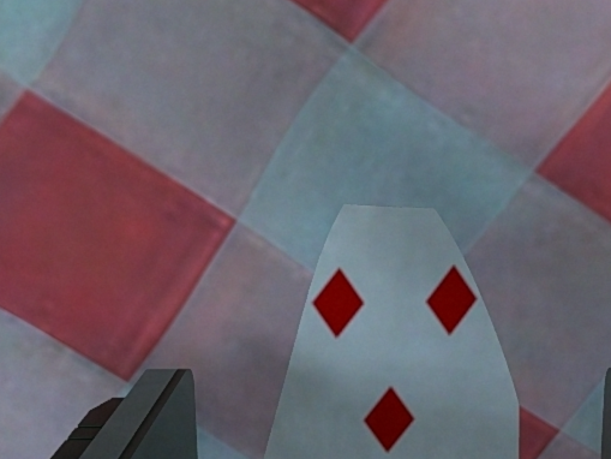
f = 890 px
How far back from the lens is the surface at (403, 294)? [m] Around 0.178 m
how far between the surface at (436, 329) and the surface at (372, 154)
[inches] Around 1.5 in
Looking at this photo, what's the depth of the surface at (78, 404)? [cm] Around 19.0 cm
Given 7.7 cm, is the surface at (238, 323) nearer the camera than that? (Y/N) N
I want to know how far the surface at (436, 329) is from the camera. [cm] Around 17.9 cm
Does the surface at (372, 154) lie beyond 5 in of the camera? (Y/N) Y
